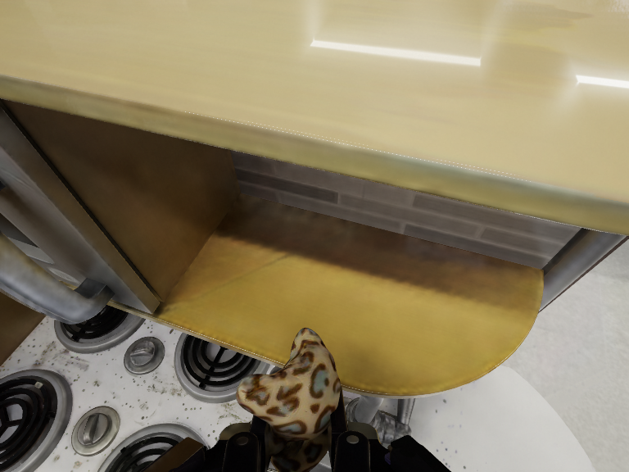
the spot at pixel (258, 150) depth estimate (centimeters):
8.0
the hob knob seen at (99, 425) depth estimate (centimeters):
40.1
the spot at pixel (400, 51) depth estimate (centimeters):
9.8
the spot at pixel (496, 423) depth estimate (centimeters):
40.9
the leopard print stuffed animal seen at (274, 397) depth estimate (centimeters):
13.3
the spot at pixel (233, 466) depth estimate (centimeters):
11.1
